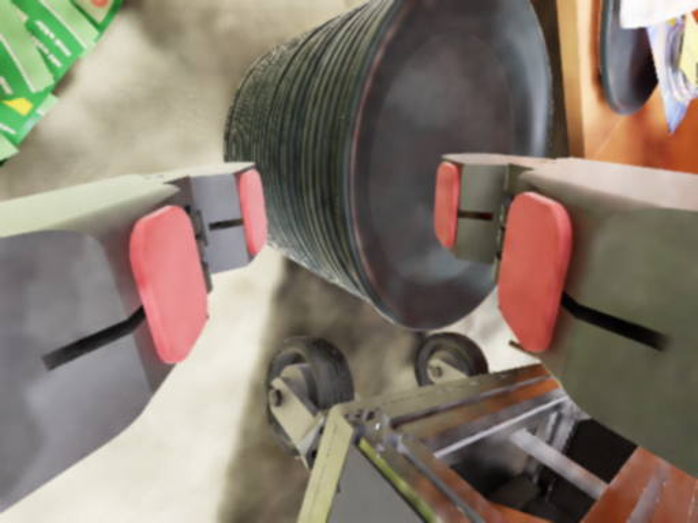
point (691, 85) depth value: 15.5 inches
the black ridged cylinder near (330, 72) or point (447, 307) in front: the black ridged cylinder near (330, 72)
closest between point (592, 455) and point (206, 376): point (206, 376)
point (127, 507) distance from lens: 15.6 inches
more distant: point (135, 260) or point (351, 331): point (351, 331)
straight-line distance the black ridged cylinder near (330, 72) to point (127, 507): 20.4 inches
